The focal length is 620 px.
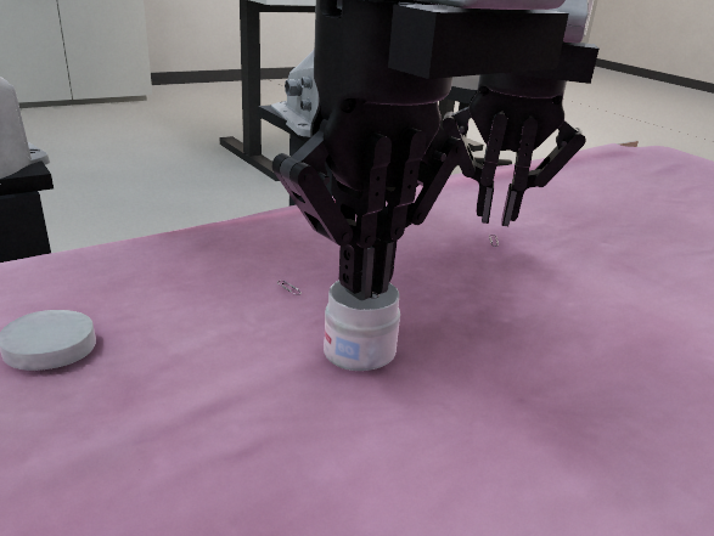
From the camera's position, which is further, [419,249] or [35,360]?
[419,249]

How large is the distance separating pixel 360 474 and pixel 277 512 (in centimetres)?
4.8

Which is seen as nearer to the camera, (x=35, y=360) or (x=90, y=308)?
(x=35, y=360)

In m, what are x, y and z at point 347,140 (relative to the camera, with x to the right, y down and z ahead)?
(-0.005, -0.067, 0.329)

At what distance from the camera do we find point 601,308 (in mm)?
502

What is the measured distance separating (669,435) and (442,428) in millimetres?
139

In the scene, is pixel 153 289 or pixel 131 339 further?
pixel 153 289

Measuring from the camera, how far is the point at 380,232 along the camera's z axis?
15.16 inches

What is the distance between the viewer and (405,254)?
0.568 m

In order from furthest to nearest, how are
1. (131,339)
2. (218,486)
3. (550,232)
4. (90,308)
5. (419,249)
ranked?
(550,232) > (419,249) > (90,308) > (131,339) > (218,486)

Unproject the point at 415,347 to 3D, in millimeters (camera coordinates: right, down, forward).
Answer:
(41, 56, 435)

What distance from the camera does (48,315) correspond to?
0.418 m

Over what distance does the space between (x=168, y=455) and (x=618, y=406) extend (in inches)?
10.75

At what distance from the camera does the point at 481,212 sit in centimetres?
60.1

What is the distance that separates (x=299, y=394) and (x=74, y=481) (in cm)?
13.0

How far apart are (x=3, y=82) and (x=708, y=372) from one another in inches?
26.84

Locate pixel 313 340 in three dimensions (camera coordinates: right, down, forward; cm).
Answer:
(-3.0, 5.1, 43.4)

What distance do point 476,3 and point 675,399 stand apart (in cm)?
29.2

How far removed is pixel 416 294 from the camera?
50.2 centimetres

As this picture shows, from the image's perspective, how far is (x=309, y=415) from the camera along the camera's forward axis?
365mm

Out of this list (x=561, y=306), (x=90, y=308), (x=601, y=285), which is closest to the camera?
(x=90, y=308)

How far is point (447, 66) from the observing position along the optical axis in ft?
0.854

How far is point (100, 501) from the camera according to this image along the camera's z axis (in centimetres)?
30.1
